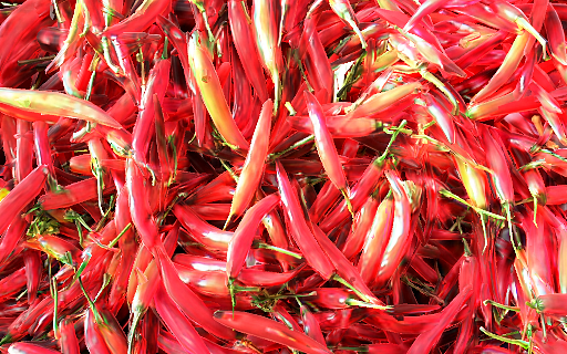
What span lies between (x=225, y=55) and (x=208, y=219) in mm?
155

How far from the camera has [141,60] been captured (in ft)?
1.57

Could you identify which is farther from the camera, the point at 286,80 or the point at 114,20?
the point at 286,80

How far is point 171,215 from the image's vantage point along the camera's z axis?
0.55 metres

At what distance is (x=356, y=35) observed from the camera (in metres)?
0.51

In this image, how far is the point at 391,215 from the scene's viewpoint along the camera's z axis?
0.50m

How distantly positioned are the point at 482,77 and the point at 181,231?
0.32m

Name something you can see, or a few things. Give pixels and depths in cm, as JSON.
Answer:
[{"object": "piled chili", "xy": [140, 304], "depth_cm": 45.6}]

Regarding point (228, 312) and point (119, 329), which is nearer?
point (228, 312)

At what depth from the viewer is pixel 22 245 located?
0.51 meters

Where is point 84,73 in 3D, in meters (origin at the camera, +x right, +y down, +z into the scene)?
(-0.168, -0.087, 0.477)

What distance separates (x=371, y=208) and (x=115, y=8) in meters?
0.28

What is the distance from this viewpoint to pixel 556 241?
52.1 cm

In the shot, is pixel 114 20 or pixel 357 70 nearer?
pixel 114 20

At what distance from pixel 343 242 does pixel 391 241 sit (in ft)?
0.14

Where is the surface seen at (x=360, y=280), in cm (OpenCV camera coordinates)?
(6.5, 8.7, 47.7)

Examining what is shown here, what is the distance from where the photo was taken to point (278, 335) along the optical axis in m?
0.47

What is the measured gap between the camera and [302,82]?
0.55m
